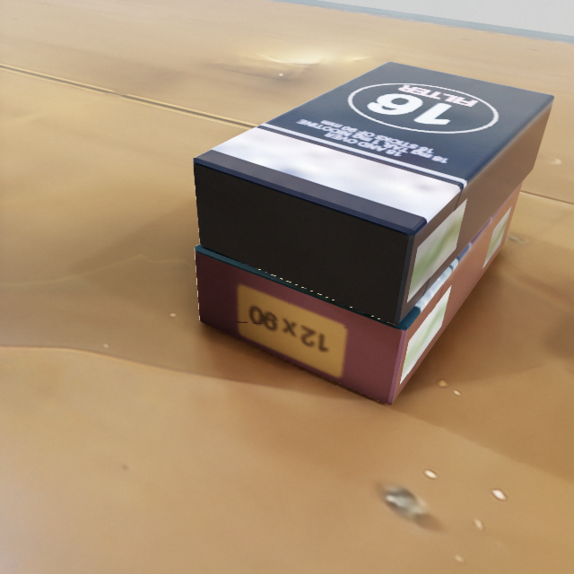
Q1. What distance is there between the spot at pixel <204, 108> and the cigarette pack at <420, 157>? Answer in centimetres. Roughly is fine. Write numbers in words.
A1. nineteen centimetres

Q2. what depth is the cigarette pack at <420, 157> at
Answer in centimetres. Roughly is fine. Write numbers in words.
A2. fourteen centimetres

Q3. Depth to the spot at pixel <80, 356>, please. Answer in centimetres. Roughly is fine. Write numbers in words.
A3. fifteen centimetres

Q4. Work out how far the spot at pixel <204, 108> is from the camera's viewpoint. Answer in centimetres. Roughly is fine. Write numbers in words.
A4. thirty centimetres

